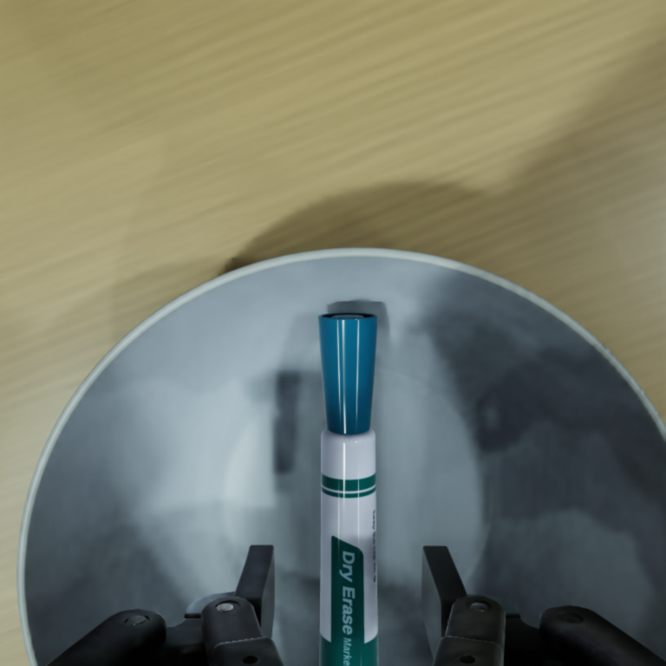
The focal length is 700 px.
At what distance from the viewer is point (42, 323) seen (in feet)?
0.768

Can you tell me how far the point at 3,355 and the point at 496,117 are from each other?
182mm

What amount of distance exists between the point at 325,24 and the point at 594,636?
189 mm

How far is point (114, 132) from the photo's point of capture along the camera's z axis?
0.228 metres

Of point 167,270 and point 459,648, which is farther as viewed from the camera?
point 167,270

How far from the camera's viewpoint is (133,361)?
0.595 ft

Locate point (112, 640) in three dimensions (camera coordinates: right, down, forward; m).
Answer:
(-0.045, 0.063, 0.143)

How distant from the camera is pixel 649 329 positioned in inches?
9.18

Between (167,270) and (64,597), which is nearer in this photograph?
(64,597)

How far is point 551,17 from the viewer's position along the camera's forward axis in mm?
223

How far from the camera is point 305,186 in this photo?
229mm

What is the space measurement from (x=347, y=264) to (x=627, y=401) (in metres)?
0.078

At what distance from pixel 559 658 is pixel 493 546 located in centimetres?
9.0

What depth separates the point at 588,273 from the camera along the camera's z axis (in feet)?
0.759

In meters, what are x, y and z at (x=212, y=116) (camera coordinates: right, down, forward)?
(-0.039, -0.070, 0.227)

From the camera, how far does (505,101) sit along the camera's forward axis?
0.226 m

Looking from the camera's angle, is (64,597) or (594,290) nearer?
(64,597)
